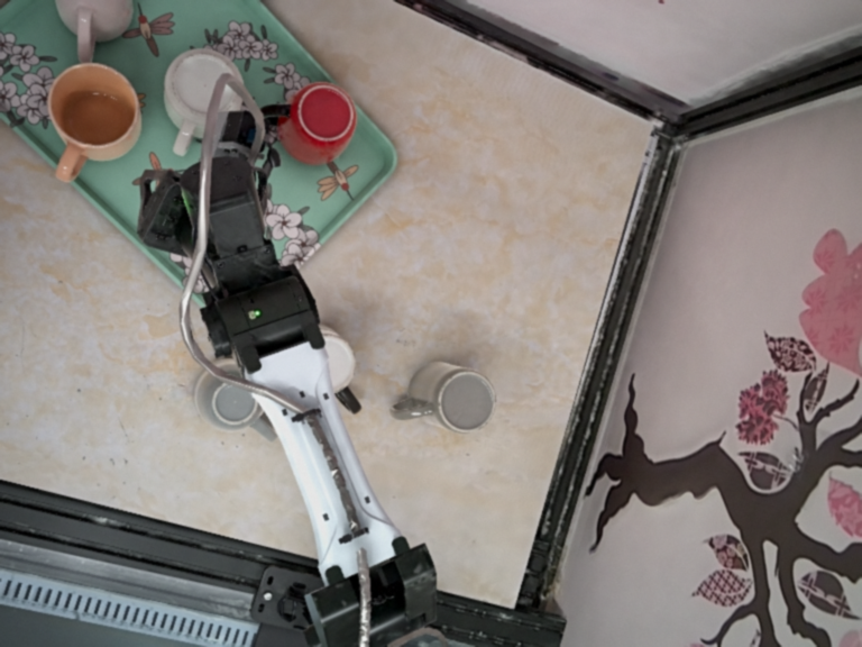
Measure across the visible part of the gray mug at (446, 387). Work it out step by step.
Real size ≈ 7.5 cm
Edge pixels: (438, 426), (451, 365)
Size in pixels = sqrt((451 - 438)^2 + (426 - 365)^2) = 62 px
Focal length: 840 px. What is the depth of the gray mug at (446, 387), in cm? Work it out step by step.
Depth = focal length * real size / size in pixels = 840 * 7.5 / 62 = 101.6 cm
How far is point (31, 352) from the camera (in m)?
0.942
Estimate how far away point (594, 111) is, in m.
1.153
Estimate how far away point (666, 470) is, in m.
1.048
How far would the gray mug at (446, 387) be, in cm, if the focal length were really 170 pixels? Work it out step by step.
Depth = focal length * real size / size in pixels = 170 * 7.5 / 62 = 20.6 cm
